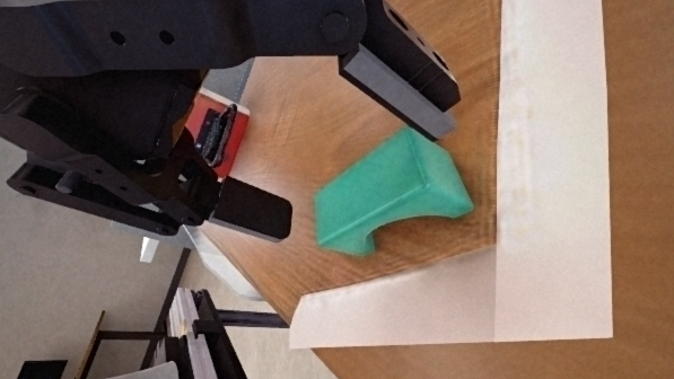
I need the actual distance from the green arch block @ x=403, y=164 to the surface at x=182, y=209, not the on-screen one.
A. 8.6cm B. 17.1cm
A
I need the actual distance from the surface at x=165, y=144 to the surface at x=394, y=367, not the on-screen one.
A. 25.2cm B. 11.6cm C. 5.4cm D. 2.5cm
B
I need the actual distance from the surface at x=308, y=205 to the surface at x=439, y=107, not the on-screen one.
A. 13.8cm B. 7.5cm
A
